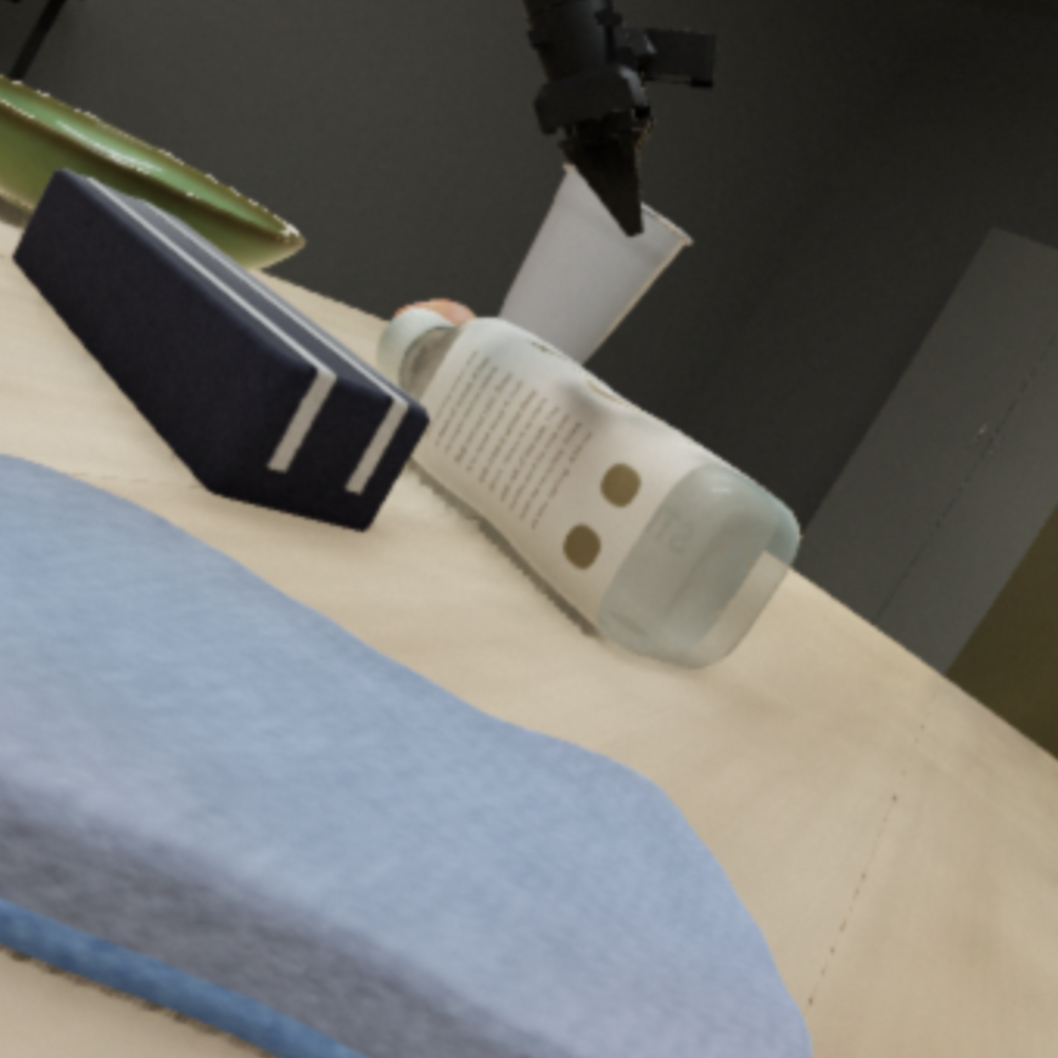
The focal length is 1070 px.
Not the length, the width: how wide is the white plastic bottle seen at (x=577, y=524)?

2.1 inches

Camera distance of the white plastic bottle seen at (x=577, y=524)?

11.7 inches

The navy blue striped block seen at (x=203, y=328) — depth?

9.1 inches

